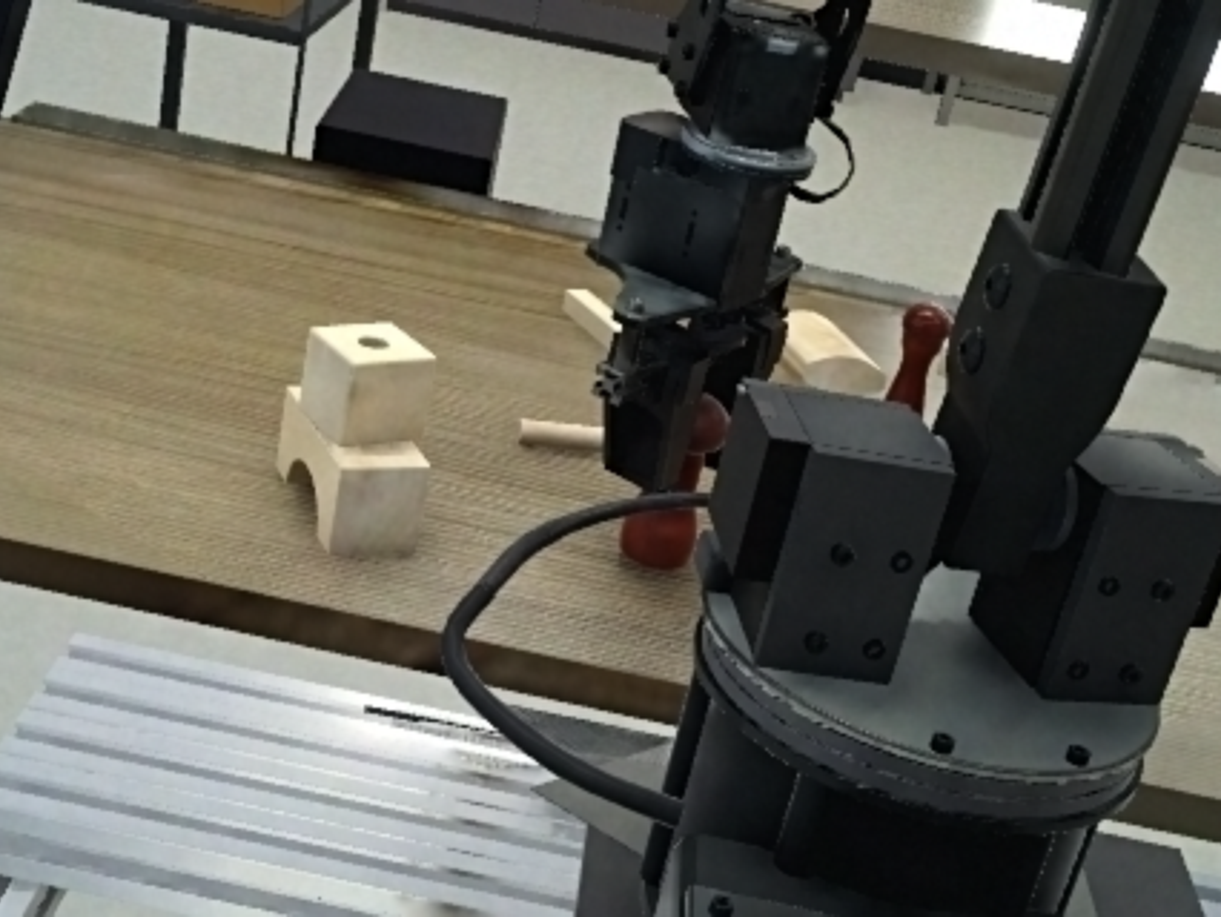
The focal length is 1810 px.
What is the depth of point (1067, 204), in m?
0.324
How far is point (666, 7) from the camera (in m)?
0.824
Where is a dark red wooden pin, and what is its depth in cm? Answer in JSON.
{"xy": [907, 388], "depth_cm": 65.7}
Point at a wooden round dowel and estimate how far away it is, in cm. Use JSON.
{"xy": [548, 437], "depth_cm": 65.1}
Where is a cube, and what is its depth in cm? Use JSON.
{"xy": [359, 373], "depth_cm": 54.3}
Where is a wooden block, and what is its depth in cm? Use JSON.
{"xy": [391, 491], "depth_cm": 55.1}
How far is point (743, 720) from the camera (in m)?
0.356
